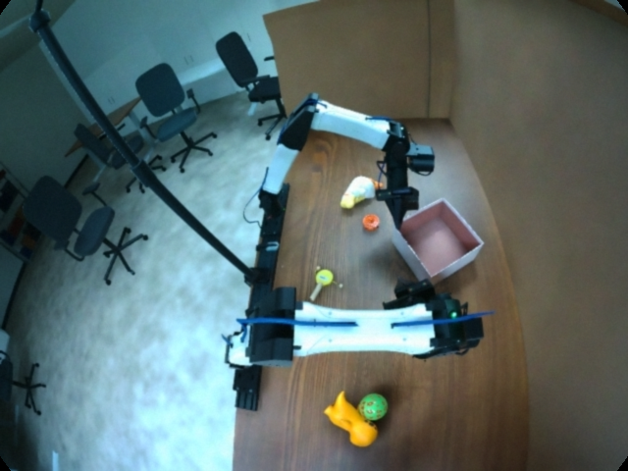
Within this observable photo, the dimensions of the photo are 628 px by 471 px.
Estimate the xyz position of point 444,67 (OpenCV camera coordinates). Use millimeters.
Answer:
(554, -716, 873)

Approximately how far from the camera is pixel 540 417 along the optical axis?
1.188 ft

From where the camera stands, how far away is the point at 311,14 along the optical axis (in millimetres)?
757

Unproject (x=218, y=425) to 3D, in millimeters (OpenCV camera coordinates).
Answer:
(-555, 1101, 1189)

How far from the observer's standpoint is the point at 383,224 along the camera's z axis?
83.8 cm

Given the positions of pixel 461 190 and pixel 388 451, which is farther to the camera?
pixel 461 190

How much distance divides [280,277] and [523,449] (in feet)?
2.933

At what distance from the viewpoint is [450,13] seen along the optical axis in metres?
0.662

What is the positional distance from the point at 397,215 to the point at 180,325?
1640 mm

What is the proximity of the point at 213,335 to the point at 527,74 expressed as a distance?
190.6 centimetres

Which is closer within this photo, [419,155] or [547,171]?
[547,171]

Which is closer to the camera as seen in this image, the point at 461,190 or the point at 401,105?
the point at 461,190

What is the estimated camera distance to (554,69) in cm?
29.9

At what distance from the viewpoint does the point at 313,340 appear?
286mm

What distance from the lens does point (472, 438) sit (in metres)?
0.435

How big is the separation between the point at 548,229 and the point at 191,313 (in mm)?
1911

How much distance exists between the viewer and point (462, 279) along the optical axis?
2.218ft
